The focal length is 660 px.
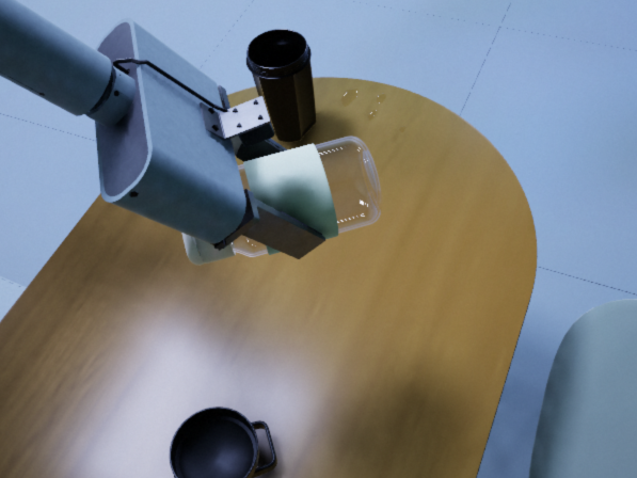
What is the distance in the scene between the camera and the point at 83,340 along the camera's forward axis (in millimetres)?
811

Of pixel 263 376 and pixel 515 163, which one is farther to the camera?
pixel 515 163

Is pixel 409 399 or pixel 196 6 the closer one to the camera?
pixel 409 399

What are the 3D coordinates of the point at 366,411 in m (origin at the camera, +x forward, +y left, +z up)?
(0.722, -0.052, -0.187)

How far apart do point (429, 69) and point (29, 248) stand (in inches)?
46.84

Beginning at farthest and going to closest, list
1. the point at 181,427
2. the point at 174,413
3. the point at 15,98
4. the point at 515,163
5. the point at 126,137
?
the point at 15,98, the point at 515,163, the point at 174,413, the point at 181,427, the point at 126,137

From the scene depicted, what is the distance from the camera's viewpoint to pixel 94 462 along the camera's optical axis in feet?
2.37

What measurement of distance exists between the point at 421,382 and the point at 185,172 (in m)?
0.43

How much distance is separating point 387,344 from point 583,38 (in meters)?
1.50

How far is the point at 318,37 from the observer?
2.04 m

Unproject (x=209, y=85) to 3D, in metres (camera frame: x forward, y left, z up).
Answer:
(0.502, 0.083, 0.117)

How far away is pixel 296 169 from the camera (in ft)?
1.71

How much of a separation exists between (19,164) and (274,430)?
144.7 cm

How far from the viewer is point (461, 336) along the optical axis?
76.0 centimetres

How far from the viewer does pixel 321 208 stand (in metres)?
0.52

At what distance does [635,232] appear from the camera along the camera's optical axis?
151.2cm

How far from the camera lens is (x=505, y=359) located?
0.74 m
